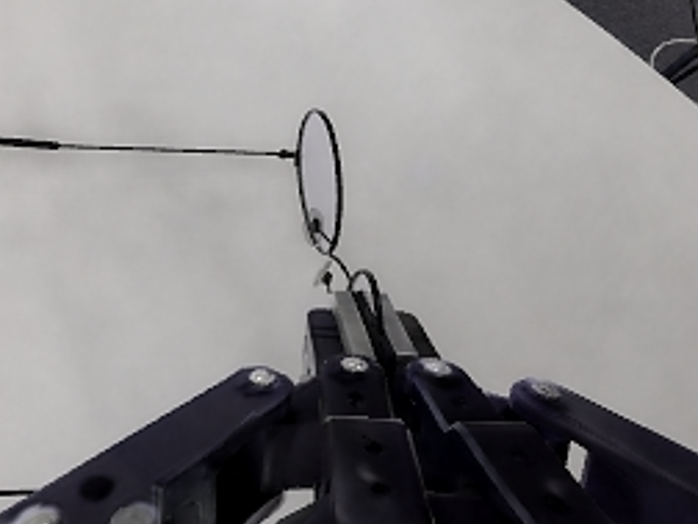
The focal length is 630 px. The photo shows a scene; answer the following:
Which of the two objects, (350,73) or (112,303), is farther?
(350,73)

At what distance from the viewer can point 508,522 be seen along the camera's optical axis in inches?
3.60

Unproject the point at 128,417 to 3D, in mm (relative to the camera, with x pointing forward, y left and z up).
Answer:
(201, 72, -50)

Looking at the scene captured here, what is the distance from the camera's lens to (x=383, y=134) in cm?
29.2

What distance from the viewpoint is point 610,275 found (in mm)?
318

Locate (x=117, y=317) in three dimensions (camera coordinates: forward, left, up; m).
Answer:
(0.210, 0.080, -0.019)

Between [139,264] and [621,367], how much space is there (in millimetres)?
208

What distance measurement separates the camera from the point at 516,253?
0.980 feet

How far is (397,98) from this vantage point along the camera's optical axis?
12.00 inches

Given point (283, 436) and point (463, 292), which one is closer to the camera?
point (283, 436)

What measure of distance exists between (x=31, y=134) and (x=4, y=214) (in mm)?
35

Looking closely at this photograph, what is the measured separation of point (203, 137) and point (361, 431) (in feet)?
0.588

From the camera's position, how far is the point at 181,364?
0.703ft

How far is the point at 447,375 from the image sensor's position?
0.127m

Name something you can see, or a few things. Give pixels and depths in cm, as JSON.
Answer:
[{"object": "black wire framed glasses", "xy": [325, 178], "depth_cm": 20.3}]

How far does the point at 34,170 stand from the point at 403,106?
0.171 m

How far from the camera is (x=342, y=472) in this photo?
0.090 metres

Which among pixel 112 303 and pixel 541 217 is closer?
pixel 112 303
